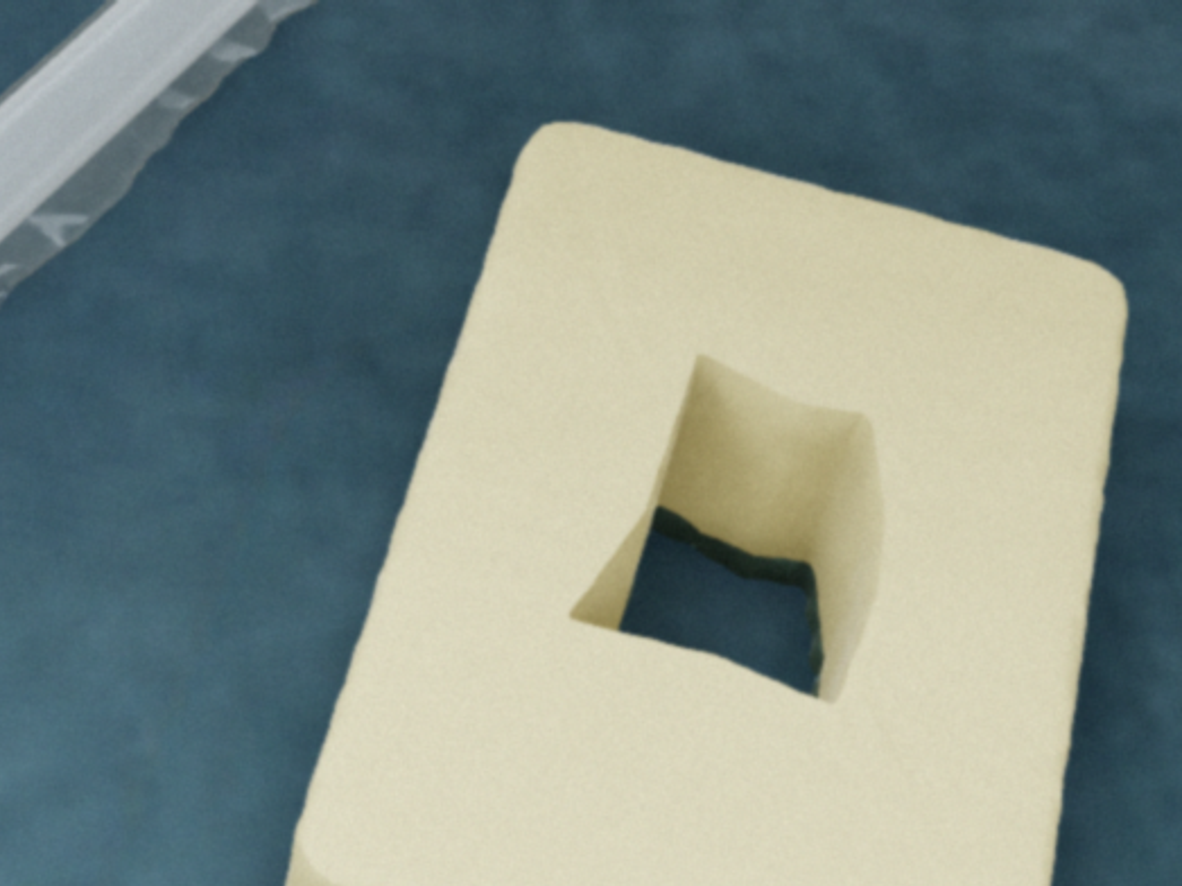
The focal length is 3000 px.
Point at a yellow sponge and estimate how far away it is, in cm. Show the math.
Location: (828, 349)
Opposite edges: (384, 566), (1067, 757)
Size in the image = √((1067 − 384)² + (757 − 566)²) = 709 px
Physical size ≈ 7.0 cm
Depth = focal length × physical size ÷ size in the image = 3000 × 7.0 ÷ 709 = 29.6 cm
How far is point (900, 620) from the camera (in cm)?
30.1
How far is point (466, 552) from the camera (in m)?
0.298
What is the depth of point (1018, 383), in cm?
32.4
